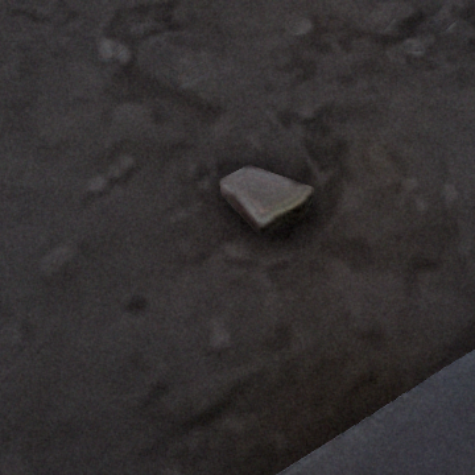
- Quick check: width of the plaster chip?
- About 0.021 m across.
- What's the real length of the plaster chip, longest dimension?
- Estimated 0.031 m.
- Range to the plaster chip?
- The depth is 0.204 m.
